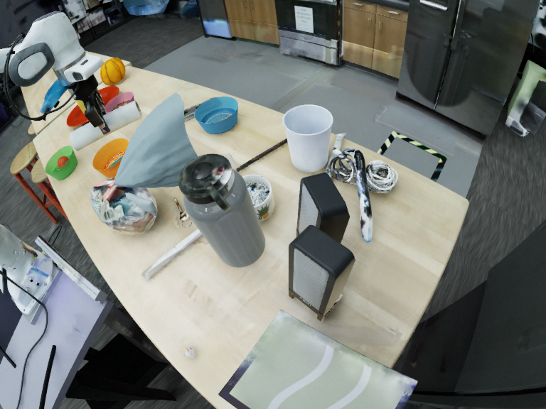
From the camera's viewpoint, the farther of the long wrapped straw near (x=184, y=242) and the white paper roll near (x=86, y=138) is the white paper roll.
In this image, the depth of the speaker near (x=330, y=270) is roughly 11.4 inches.
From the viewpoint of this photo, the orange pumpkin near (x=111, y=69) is 38.5 inches away.
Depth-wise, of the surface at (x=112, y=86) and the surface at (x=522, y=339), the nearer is the surface at (x=522, y=339).
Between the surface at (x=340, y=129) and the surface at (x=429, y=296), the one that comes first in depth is the surface at (x=429, y=296).
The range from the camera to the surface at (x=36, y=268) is 25.1 inches.
